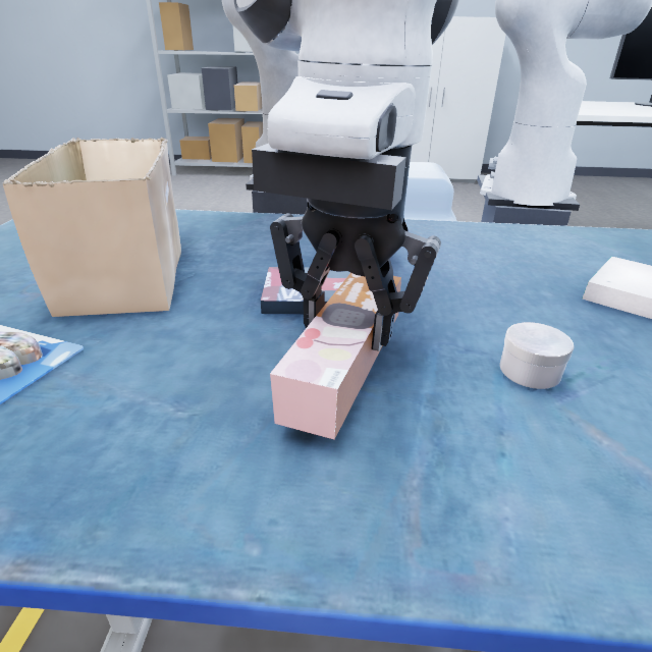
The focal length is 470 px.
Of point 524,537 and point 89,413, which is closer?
point 524,537

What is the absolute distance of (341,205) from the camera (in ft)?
1.06

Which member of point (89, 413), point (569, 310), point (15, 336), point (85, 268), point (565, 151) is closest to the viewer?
point (89, 413)

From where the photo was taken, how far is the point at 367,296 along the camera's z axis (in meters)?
0.45

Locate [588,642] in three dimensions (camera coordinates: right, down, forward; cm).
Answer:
(14.1, 17.0, 25.2)

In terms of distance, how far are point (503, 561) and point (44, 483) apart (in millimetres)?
313

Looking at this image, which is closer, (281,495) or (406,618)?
(406,618)

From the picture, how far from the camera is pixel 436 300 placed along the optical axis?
0.58 meters

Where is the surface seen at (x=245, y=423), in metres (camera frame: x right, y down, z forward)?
(-0.067, 0.080, 0.386)

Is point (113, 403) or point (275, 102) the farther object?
point (275, 102)

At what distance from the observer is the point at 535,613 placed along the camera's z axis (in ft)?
0.85

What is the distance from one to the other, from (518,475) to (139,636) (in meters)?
0.90

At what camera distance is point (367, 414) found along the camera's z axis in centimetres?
39.9

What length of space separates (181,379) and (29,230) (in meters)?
0.22

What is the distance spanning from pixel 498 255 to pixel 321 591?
1.884ft

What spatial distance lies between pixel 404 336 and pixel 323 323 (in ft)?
0.46

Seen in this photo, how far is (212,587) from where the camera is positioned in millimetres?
270

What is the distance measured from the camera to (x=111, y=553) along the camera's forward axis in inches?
11.28

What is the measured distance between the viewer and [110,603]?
0.27 m

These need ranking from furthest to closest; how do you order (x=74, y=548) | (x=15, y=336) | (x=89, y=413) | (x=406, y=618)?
(x=15, y=336) → (x=89, y=413) → (x=74, y=548) → (x=406, y=618)

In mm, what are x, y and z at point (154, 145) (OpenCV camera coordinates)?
(-240, -252, 654)

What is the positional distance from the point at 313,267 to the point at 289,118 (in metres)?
0.14

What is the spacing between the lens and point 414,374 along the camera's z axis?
1.471 feet
